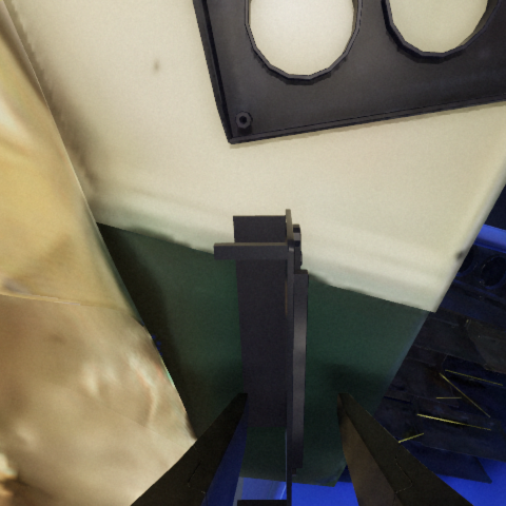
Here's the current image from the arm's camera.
### Determine the left-right offset of the spot at pixel (455,57) from the fingertips. (Unit: inches) Return JSON. Positive means right.
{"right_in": 2.5}

### how far the long dark casing seen at (283,309) from gripper fingers
(Unit: inches) Return JSON.
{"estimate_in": 1.9}

